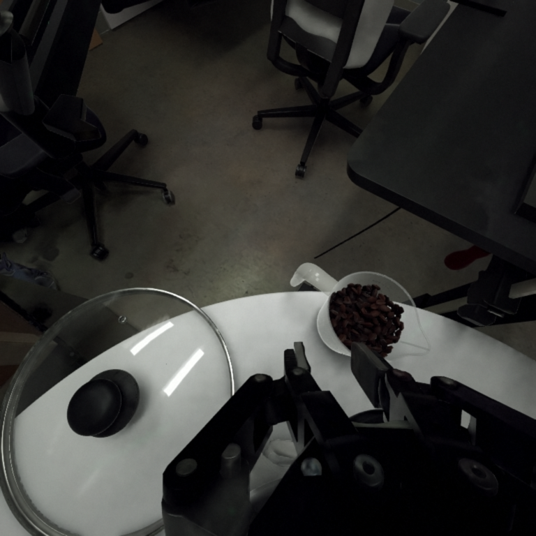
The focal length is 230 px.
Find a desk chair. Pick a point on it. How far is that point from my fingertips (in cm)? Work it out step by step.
Where the fingertips would meet: at (326, 356), depth: about 15.8 cm
Desk chair: at (340, 26), depth: about 75.9 cm
Ahead = object depth - fingertip depth = 75.9 - 15.8 = 60.1 cm
Right of the fingertips: about 19.6 cm
Down from the fingertips: about -84.7 cm
Distance = sqrt(ahead^2 + right^2 + down^2) = sqrt(60.1^2 + 19.6^2 + (-84.7)^2) = 105.7 cm
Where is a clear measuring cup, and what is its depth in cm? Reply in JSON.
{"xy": [410, 339], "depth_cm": 21.1}
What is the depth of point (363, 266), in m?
1.05
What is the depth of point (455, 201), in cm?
22.4
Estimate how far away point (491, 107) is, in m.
0.26
